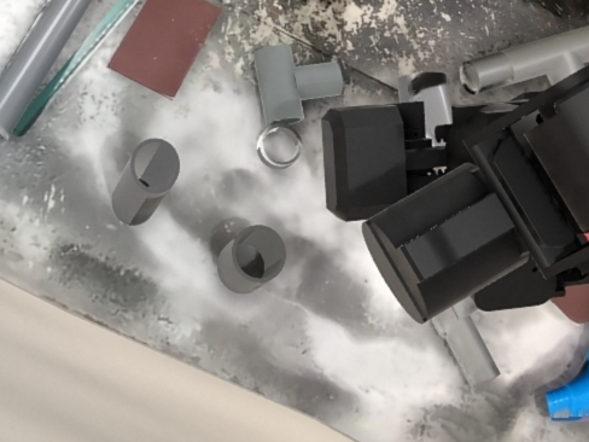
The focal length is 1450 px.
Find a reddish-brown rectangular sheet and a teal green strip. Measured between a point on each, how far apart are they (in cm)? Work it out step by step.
Reddish-brown rectangular sheet: pixel (174, 28), depth ≈ 94.8 cm
Teal green strip: pixel (89, 47), depth ≈ 93.7 cm
Gap across the image ≈ 5.6 cm
Depth gap = 94.8 - 93.7 = 1.1 cm
Total distance = sqrt(gap across the image^2 + depth gap^2) = sqrt(5.6^2 + 1.1^2) = 5.7 cm
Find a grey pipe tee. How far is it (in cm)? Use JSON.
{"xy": [550, 51], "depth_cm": 96.3}
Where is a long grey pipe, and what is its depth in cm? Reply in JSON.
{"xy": [3, 93], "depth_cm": 89.8}
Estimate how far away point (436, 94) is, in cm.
93.3
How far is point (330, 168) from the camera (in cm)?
80.1
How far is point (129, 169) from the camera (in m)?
0.824
